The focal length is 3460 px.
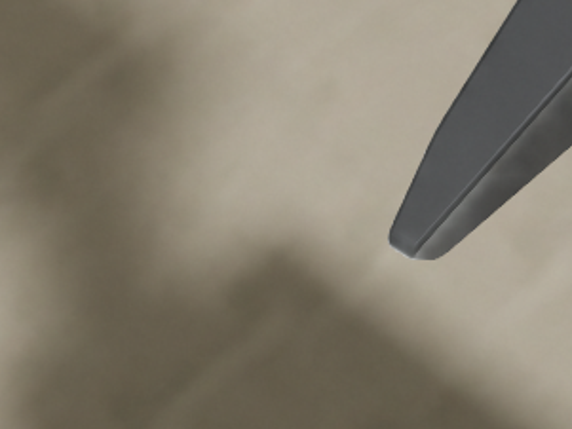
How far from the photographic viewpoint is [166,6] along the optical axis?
5.719ft

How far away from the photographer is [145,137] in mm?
1701

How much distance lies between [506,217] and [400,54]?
109 mm

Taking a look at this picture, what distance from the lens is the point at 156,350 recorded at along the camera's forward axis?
1636mm

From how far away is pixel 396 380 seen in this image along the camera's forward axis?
1626mm

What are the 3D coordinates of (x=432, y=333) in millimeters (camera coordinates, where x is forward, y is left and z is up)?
(1639, -69, -56)

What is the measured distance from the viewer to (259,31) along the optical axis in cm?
173.4

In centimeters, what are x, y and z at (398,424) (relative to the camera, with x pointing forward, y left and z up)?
(161.3, -5.2, -9.8)

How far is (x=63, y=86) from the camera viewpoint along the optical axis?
171.8 cm

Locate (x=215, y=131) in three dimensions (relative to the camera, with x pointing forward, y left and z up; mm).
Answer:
(1702, 35, 41)

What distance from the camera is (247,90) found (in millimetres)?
1715

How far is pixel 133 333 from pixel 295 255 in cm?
8.8

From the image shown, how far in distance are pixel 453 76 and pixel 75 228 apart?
205 mm

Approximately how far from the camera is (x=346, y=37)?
5.681 feet

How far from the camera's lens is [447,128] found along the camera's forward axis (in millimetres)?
392

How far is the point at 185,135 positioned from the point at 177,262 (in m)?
0.073
